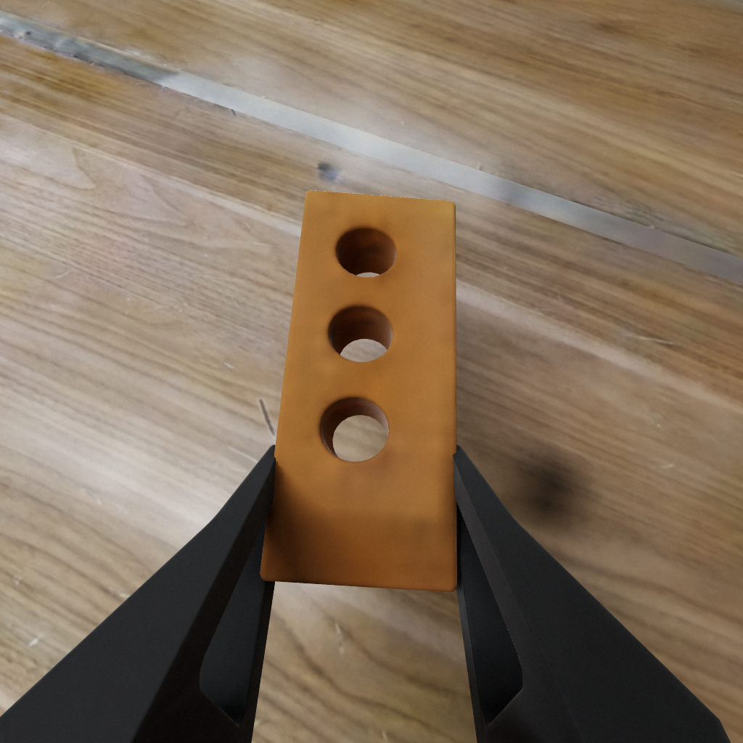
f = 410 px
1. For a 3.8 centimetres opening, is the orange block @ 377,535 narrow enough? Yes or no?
No.
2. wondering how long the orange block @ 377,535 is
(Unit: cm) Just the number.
11.6
